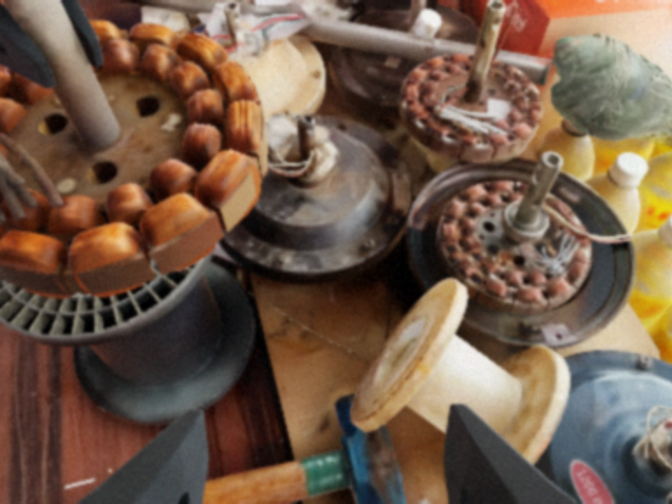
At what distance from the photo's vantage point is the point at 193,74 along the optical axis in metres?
0.23

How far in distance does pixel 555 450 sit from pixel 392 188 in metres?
0.26

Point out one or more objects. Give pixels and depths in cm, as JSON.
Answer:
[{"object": "cream plastic spool", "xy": [426, 338], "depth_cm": 36.5}, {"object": "green headed pole", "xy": [620, 83], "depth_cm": 52.0}, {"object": "wound stator", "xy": [490, 221], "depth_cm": 47.9}]

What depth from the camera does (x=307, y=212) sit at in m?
0.49

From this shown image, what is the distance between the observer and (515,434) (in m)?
0.37

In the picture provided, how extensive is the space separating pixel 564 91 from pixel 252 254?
323 mm

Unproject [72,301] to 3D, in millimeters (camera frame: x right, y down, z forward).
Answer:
(-158, 30, 346)

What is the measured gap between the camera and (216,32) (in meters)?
0.60

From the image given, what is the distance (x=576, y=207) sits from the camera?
50.7cm

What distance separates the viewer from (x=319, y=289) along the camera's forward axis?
53.5 cm

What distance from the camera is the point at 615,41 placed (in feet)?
1.75

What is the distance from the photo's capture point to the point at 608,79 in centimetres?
52.1

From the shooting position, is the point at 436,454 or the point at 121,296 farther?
the point at 436,454

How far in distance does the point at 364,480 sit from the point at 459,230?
0.678 feet

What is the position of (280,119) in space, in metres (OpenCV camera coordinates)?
(-0.047, -0.112, 0.488)

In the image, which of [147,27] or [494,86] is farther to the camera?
[494,86]

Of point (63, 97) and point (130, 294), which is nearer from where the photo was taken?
point (63, 97)

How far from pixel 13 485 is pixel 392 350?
311 mm
